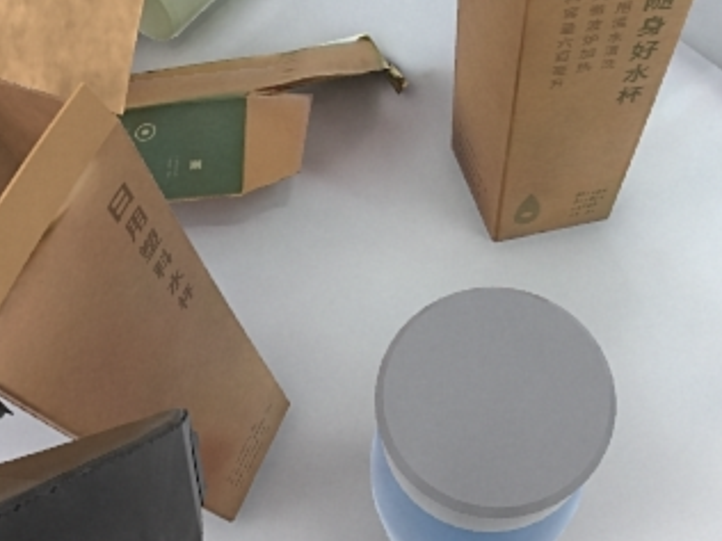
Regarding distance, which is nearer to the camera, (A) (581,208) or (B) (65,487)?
(B) (65,487)

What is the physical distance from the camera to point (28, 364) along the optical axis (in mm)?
153

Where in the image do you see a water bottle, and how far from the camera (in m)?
(512, 361), 0.136 m

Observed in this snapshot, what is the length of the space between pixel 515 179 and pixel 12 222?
23.2cm

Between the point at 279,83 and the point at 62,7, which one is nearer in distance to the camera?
the point at 62,7

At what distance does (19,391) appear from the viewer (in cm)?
15.2

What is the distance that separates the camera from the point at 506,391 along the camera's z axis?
13.4 cm

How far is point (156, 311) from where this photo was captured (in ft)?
0.65

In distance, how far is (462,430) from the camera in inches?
5.17

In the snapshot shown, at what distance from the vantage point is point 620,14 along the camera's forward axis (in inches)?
9.34

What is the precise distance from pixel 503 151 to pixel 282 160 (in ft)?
0.35

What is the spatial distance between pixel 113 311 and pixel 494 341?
93 millimetres

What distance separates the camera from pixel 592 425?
13.0 centimetres

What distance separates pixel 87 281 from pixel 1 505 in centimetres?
12.5

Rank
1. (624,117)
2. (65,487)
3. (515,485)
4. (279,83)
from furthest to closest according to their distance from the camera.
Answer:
(279,83)
(624,117)
(515,485)
(65,487)

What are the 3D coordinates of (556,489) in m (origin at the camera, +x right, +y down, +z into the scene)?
(0.033, 0.037, 0.125)

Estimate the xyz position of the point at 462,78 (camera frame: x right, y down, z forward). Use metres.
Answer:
(0.044, -0.086, 0.335)

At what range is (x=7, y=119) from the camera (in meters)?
0.18
